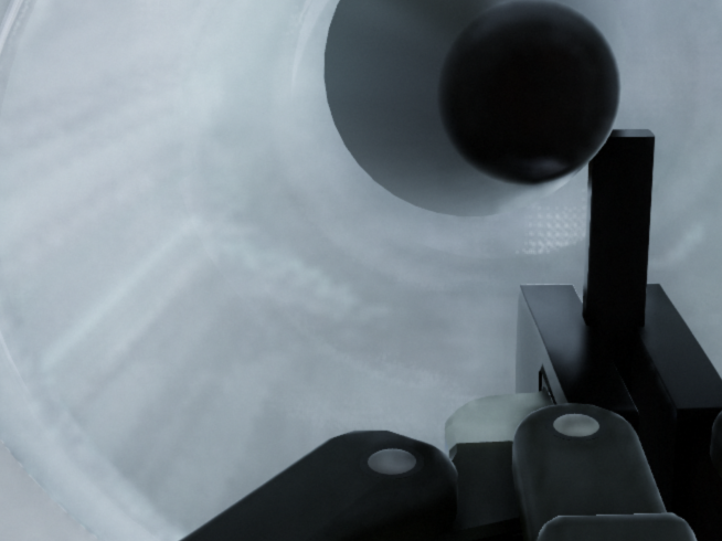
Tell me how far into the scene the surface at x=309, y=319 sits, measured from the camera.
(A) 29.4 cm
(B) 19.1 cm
(B) 19.1 cm
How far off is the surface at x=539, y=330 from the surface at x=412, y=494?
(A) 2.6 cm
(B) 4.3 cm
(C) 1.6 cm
(B) 4.3 cm
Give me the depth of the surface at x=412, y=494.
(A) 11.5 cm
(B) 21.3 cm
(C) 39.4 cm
(A) 11.5 cm
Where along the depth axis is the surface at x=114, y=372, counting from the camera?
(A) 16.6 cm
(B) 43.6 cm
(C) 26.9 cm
(A) 16.6 cm
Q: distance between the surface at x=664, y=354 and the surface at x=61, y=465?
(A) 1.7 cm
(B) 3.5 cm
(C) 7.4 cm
(C) 7.4 cm
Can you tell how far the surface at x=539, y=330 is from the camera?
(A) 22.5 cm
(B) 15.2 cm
(B) 15.2 cm
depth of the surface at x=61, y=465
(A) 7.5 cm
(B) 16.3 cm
(B) 16.3 cm
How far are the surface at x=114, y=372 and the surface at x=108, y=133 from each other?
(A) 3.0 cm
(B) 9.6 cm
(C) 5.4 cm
(A) 3.0 cm
